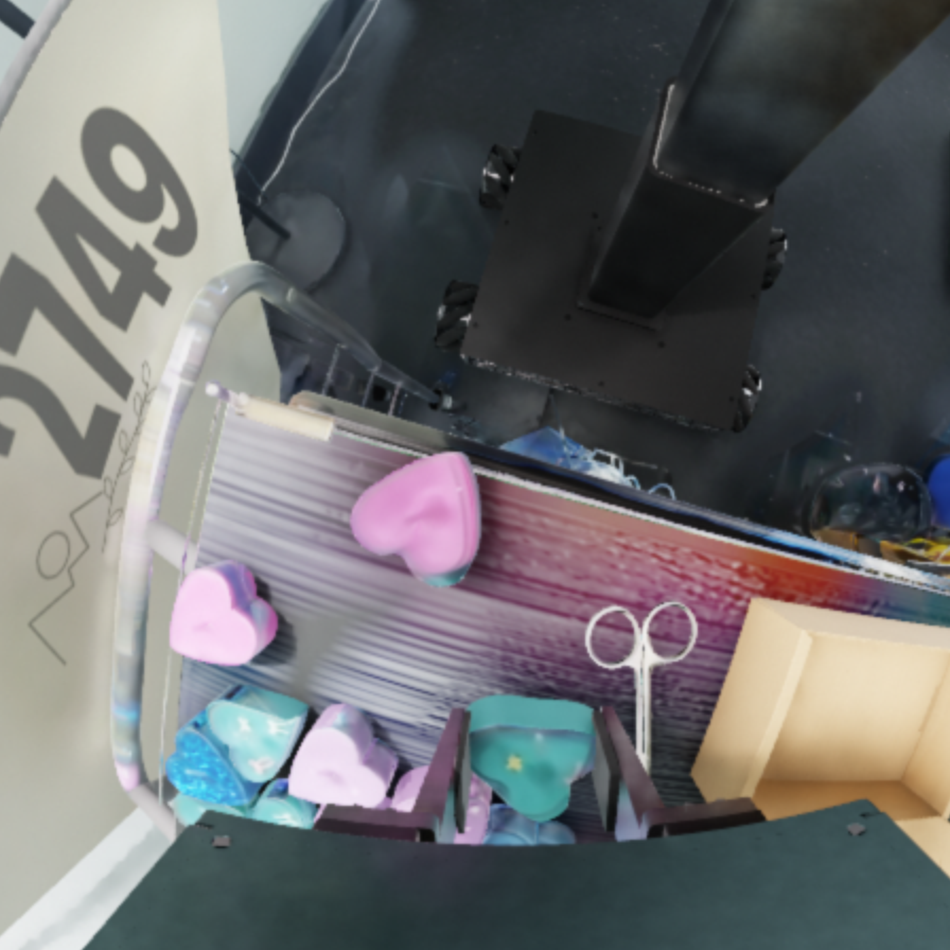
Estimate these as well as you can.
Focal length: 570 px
**Question:** How much left-right adjustment before the fingers are lined up with the pink heart candle at (408,518)? Use centimeters.
**Answer:** 4.2 centimetres to the left

**Question:** Q: how far are the fingertips from the lilac heart candle at (359,772)? Use centimeters.
**Answer:** 7.1 centimetres

**Question:** What up/down adjustment of the end effector, in its own frame, centers it on the pink heart candle at (408,518)? Use centimeters.
**Answer:** 7.7 centimetres up

**Question:** In gripper-forward terms, how far away is the pink heart candle at (408,518) from the tips? Use centimeters.
**Answer:** 1.1 centimetres

